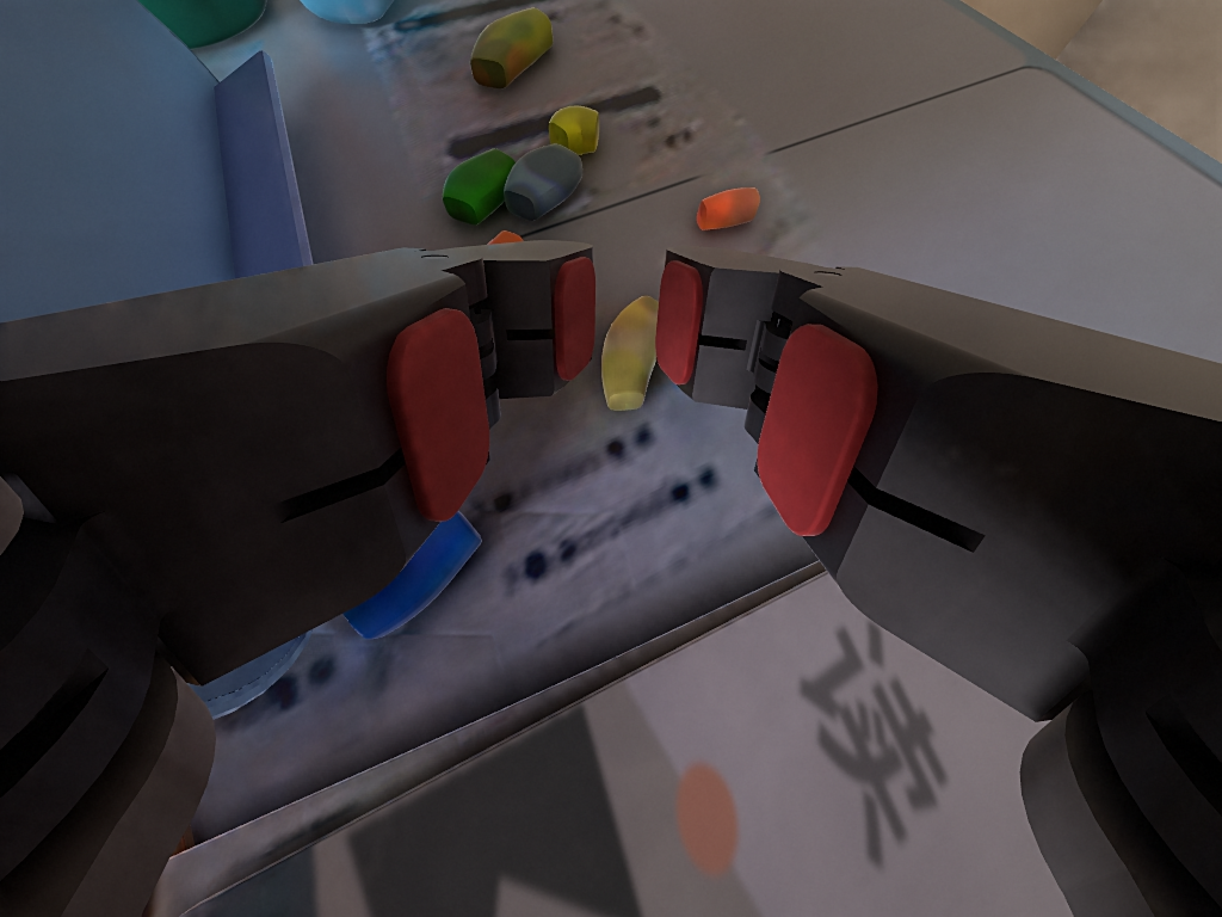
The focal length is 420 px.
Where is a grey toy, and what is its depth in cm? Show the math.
Position in the image: (563, 168)
Opposite edges: (506, 204), (577, 155)
Span in pixels = √((577 - 506)² + (204 - 155)²) = 86 px
Actual span ≈ 4.5 cm
Depth = focal length · actual span / span in pixels = 420 · 4.5 / 86 = 22.0 cm
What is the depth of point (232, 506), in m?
0.049
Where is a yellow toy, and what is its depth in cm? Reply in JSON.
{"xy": [621, 387], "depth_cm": 16.3}
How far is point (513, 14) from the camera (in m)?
0.262
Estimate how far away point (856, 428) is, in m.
0.060
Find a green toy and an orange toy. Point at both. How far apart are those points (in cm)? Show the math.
Green toy: at (473, 190), depth ≈ 20.3 cm
Orange toy: at (745, 201), depth ≈ 20.6 cm
Gap across the image ≈ 13.1 cm
Depth gap = 20.6 - 20.3 = 0.3 cm
Straight-line distance = √(gap across the image² + depth gap²) = √(13.1² + 0.3²) = 13.1 cm
